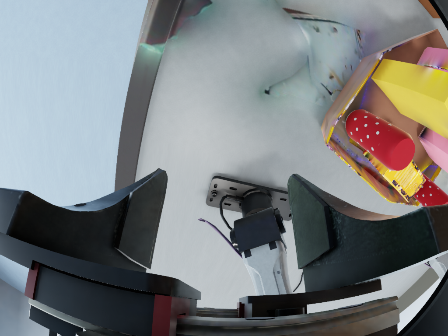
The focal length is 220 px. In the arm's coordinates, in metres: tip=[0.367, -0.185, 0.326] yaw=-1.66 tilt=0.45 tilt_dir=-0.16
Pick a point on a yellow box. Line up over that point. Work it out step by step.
Yellow box: at (421, 90)
Where the gripper would land: (223, 99)
Gap right in the picture: about 0.252 m
Gap up in the picture: about 0.074 m
Picture right, in the arm's axes = (cos(yaw), sin(yaw)) = (cos(-1.66), sin(-1.66)) = (-0.089, -0.996)
Picture up, in the arm's axes = (-sin(yaw), cos(yaw)) = (0.996, -0.089)
Move = gap right * picture right + gap up * picture up = 0.252 * (-0.089, -0.996) + 0.074 * (0.996, -0.089) = (0.051, -0.258) m
Target = tip + move = (0.367, -0.185) + (0.051, -0.258) = (0.418, -0.443) m
Length of the move = sqrt(0.051^2 + (-0.258)^2) = 0.263 m
Lined up already (within 0.02 m)? 0.263 >= 0.02, so no
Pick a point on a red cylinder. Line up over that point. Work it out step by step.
Red cylinder: at (399, 154)
Where the gripper would land: (223, 99)
Gap right in the picture: about 0.229 m
Gap up in the picture: about -0.016 m
Picture right, in the arm's axes = (cos(yaw), sin(yaw)) = (cos(-1.66), sin(-1.66)) = (-0.089, -0.996)
Picture up, in the arm's axes = (-sin(yaw), cos(yaw)) = (0.996, -0.089)
Move = gap right * picture right + gap up * picture up = 0.229 * (-0.089, -0.996) + (-0.016) * (0.996, -0.089) = (-0.036, -0.227) m
Target = tip + move = (0.367, -0.185) + (-0.036, -0.227) = (0.331, -0.412) m
Length of the move = sqrt((-0.036)^2 + (-0.227)^2) = 0.230 m
Lined up already (within 0.02 m)? 0.230 >= 0.02, so no
